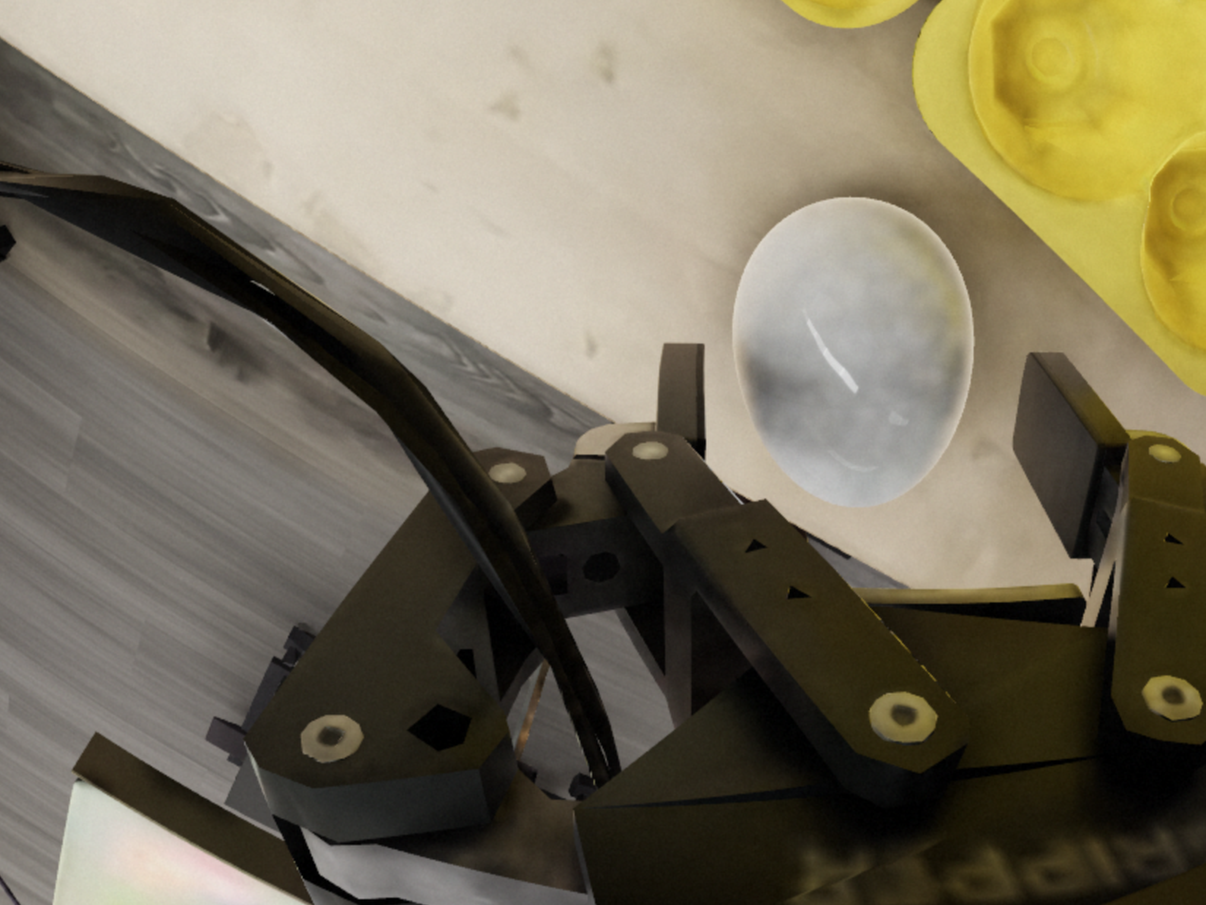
<question>Say the depth of the white egg near (x=896, y=335). Use inches.</question>
<answer>6</answer>
<question>Can the hand, opened 0.78 inches, get around the white egg near (x=896, y=335)?</question>
<answer>No</answer>
